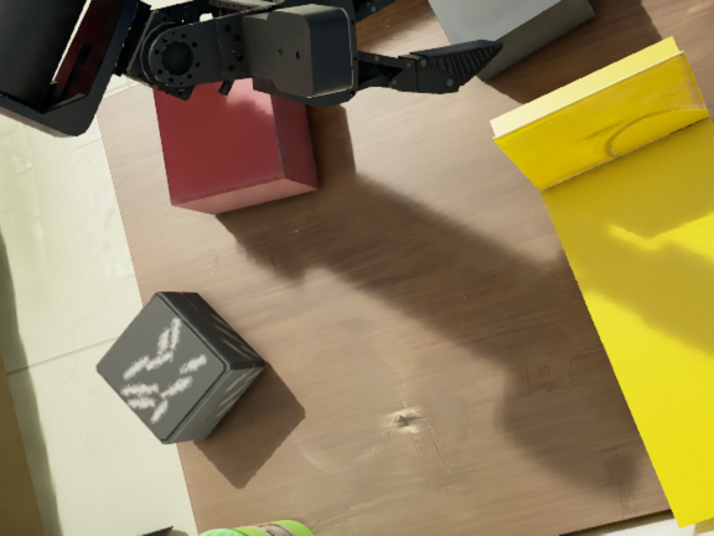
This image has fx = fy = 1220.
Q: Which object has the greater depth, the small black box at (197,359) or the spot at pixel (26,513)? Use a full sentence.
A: Checking the small black box at (197,359) against the spot at pixel (26,513), the farther from the camera turns out to be the spot at pixel (26,513).
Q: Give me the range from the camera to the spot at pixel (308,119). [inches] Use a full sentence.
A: The spot at pixel (308,119) lies at roughly 44.5in from the camera.
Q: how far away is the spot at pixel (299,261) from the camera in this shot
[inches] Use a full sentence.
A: From the look of it, the spot at pixel (299,261) is 44.3in from the camera.
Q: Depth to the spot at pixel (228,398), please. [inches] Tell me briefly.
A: The depth of the spot at pixel (228,398) is 43.6in.
